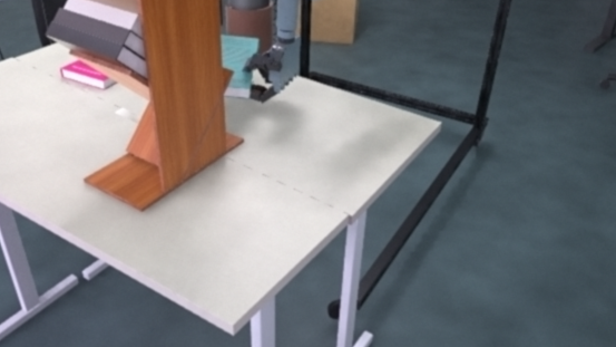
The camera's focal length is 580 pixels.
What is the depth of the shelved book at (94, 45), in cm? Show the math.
Real span ~ 18.7 cm
Opposite edges: (49, 27), (145, 67)
Span in pixels = sqrt((145 - 49)**2 + (67 - 27)**2) = 104 px
Distance = focal length * real span / span in pixels = 580 * 18.7 / 104 = 104.3 cm
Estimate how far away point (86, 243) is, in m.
1.008
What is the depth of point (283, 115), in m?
1.401
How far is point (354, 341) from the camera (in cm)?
183.0
